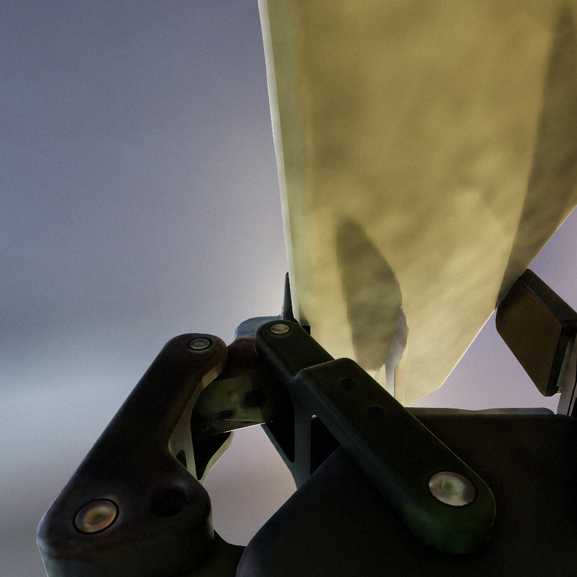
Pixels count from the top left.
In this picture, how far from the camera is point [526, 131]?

roughly 0.099 meters

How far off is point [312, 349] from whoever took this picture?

roughly 0.111 meters

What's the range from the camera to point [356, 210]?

roughly 0.103 meters

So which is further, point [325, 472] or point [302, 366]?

point [302, 366]

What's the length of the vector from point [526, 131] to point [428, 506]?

roughly 0.071 meters

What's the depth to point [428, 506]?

roughly 0.068 meters

